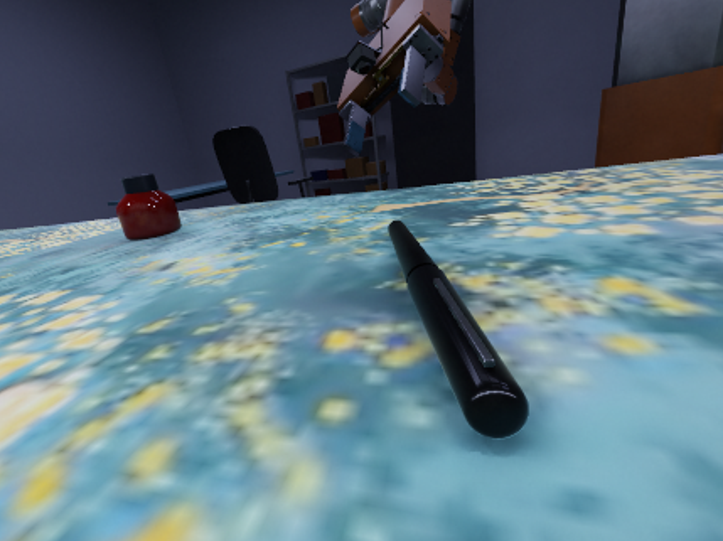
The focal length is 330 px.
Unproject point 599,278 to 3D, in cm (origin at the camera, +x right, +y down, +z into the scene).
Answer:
(7.4, 0.3, 10.9)

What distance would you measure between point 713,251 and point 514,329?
3.39 inches

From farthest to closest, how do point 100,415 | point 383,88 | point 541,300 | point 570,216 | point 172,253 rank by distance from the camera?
point 383,88
point 172,253
point 570,216
point 541,300
point 100,415

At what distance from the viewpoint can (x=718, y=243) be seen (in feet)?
0.41

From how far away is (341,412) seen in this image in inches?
2.67

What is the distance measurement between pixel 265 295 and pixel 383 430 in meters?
0.08

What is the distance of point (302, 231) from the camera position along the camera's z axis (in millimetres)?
226

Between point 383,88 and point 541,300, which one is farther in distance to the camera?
point 383,88

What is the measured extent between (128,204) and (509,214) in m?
0.28

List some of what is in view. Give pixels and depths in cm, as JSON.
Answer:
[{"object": "black pen cap", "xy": [442, 304], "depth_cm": 7.9}, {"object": "red ink bottle", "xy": [152, 223], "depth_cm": 27.0}, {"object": "black pen barrel", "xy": [415, 257], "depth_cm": 11.3}]

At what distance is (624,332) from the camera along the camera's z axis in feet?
0.27

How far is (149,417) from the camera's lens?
0.237 ft

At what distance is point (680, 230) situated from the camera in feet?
0.46

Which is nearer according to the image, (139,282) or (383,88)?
(139,282)

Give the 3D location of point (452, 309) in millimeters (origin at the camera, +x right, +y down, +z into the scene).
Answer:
(19, 8, 72)

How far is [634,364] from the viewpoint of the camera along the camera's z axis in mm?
72

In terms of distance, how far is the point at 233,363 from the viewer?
8.8cm

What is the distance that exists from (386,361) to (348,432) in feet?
0.07
